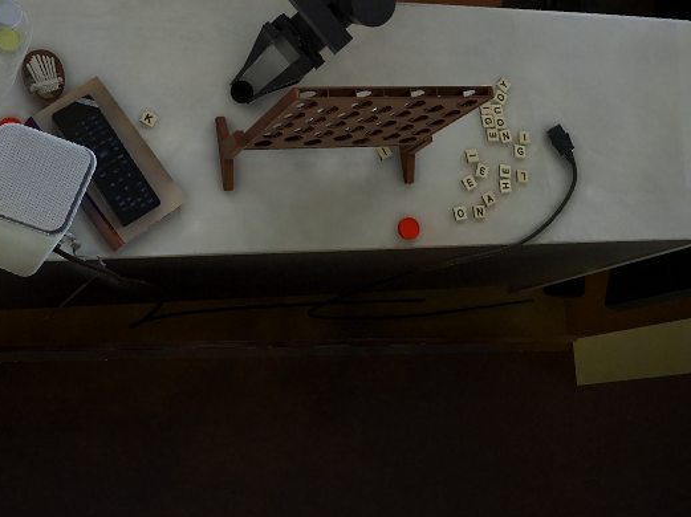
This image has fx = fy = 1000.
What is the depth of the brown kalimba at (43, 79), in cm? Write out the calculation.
True size ~ 6.8 cm
Endpoints: (43, 49), (43, 103)
Apparent size = 103 - 49 = 54 px
Distance from the camera = focal length * true size / apparent size = 1000 * 6.8 / 54 = 125.9 cm
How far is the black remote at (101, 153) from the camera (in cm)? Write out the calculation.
True size ~ 15.9 cm
Endpoints: (69, 104), (142, 215)
Apparent size = sqrt((142 - 69)**2 + (215 - 104)**2) = 133 px
Distance from the camera = focal length * true size / apparent size = 1000 * 15.9 / 133 = 119.5 cm
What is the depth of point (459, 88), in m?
1.152
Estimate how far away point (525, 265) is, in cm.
173.6
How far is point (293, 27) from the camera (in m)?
1.245
